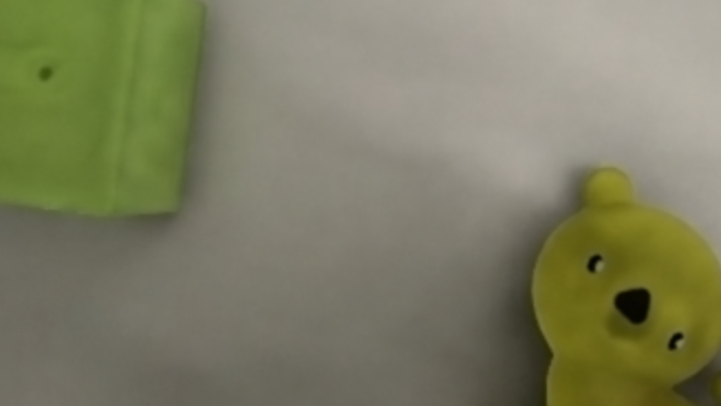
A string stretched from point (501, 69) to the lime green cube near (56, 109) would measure 0.11 meters.
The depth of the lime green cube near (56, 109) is 0.24 meters.
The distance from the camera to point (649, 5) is 0.28 meters.
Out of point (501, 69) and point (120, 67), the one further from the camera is point (501, 69).
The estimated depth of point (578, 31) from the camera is 0.28 meters.
